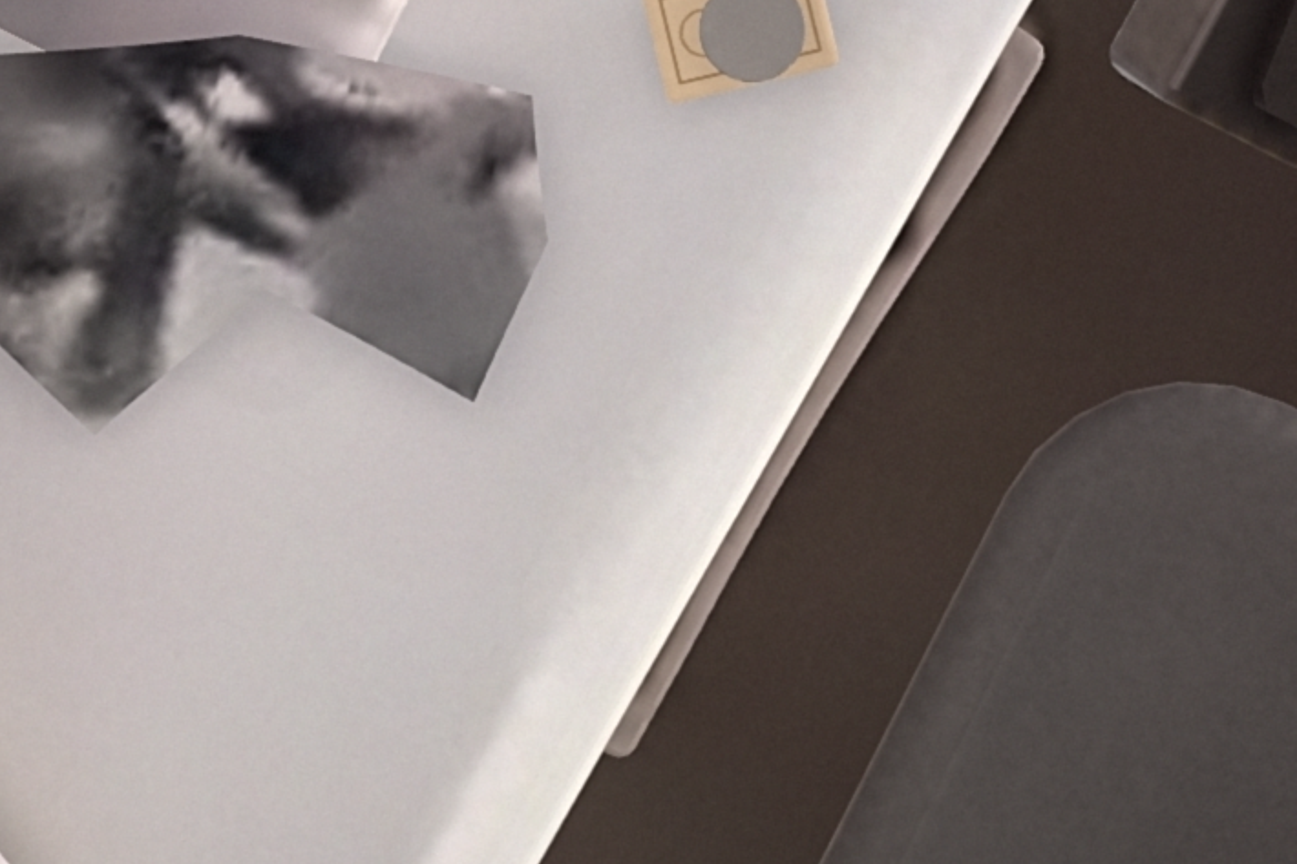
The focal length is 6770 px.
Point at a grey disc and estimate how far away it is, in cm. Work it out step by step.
Location: (766, 44)
Edges: (700, 30), (805, 30)
Apparent size = 805 − 700 = 105 px
Real size ≈ 2.3 cm
Distance from the camera = focal length × real size ÷ apparent size = 6770 × 2.3 ÷ 105 = 148.3 cm
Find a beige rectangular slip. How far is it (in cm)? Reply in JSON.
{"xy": [674, 30], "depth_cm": 145.9}
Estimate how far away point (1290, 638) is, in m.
1.902
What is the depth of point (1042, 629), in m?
1.907
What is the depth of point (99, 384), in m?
1.458
